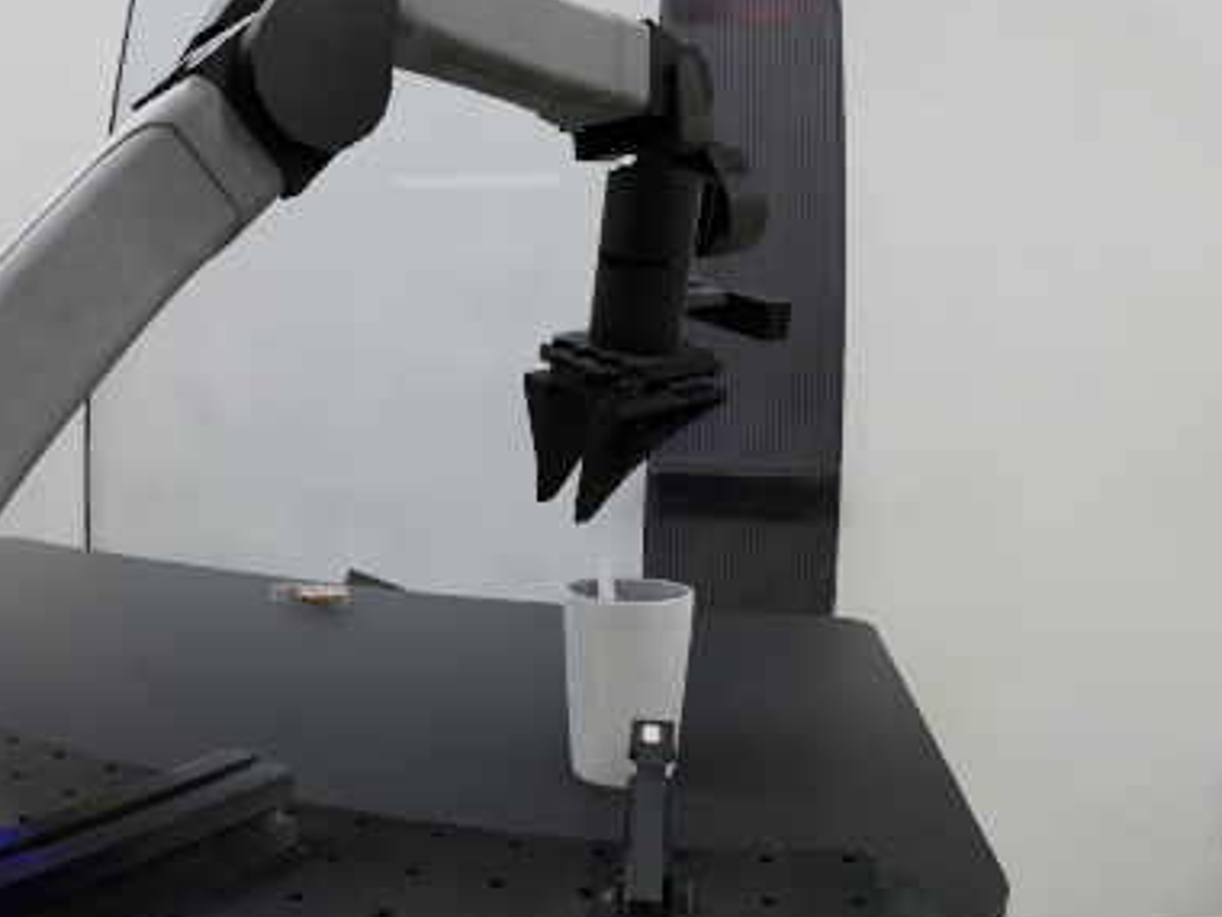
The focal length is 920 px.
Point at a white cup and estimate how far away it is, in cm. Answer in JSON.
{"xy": [638, 674], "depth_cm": 54.7}
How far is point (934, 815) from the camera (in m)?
0.499
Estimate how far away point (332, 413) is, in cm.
158.6
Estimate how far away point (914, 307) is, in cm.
142.4
